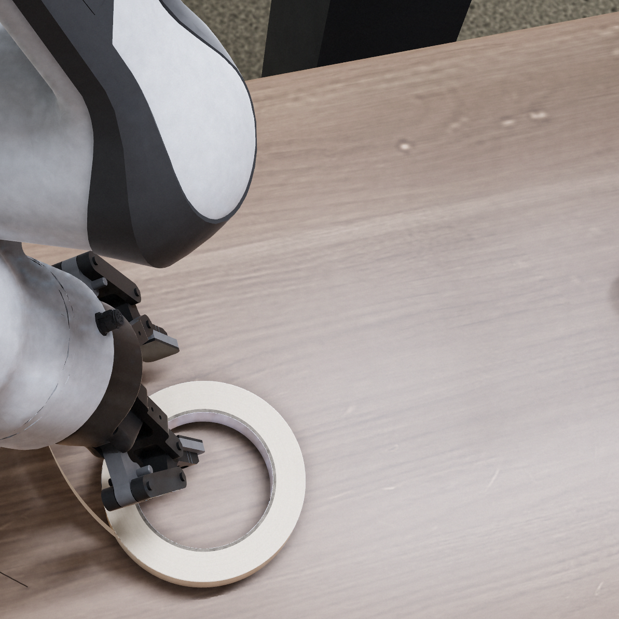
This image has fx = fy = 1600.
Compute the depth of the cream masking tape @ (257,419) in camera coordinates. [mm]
924 millimeters.
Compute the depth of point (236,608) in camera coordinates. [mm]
914 millimeters.
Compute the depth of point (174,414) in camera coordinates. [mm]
920 millimeters.
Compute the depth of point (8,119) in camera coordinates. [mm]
616 millimeters.
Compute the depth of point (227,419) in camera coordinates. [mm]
930 millimeters.
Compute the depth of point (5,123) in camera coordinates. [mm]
617 millimeters.
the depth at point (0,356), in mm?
651 millimeters.
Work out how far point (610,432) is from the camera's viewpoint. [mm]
965 millimeters.
